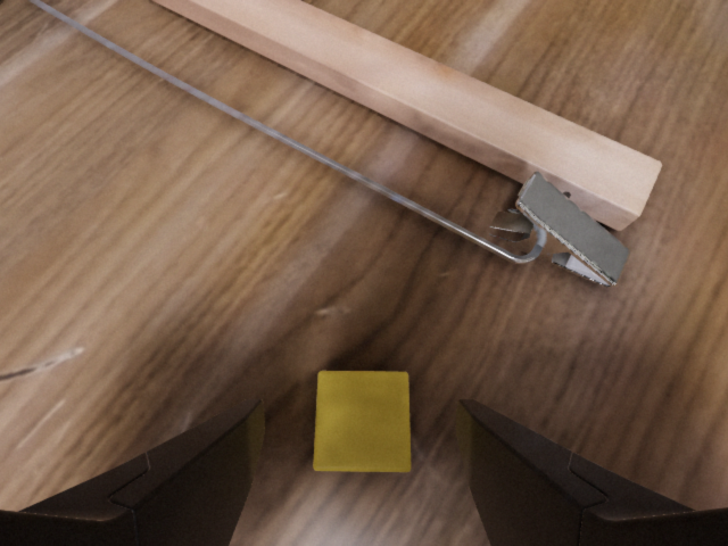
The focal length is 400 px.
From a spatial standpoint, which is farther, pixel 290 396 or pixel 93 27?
pixel 93 27

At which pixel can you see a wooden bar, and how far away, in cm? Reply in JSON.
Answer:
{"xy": [563, 215], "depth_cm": 13.5}

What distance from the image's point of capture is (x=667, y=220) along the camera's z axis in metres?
0.157

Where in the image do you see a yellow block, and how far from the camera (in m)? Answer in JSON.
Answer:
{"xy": [349, 410], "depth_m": 0.107}

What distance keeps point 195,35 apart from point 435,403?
0.202m

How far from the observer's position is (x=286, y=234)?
15.5 centimetres

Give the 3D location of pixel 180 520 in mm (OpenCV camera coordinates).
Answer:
(-30, 40, 64)

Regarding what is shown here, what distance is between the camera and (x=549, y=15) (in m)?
0.199

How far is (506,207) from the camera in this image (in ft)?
0.522

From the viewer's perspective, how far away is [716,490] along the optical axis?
12.2 cm

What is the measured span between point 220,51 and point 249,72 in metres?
0.021

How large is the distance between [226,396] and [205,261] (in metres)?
0.051

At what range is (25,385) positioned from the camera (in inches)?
5.30

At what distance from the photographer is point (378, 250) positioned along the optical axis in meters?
0.152

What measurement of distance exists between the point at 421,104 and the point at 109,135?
13.5 centimetres

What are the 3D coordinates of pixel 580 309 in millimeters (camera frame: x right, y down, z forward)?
(78, 13, 144)

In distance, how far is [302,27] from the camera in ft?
0.573

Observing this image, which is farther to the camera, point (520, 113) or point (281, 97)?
point (281, 97)
